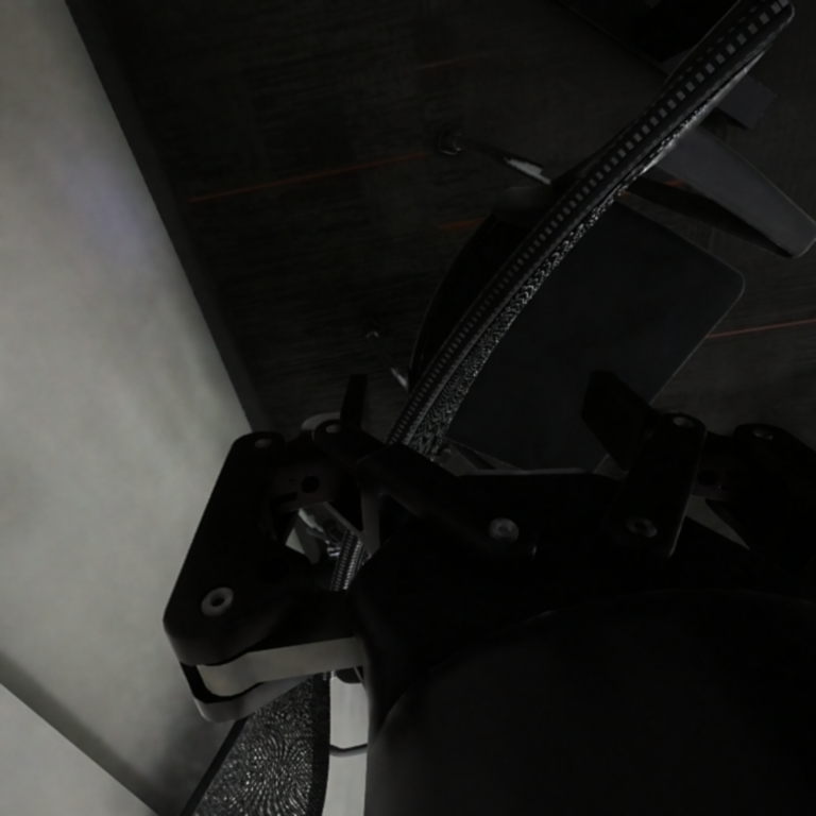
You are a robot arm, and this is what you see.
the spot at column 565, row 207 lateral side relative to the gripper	Right.
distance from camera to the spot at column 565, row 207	7 in.
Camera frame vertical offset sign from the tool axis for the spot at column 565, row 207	Up.
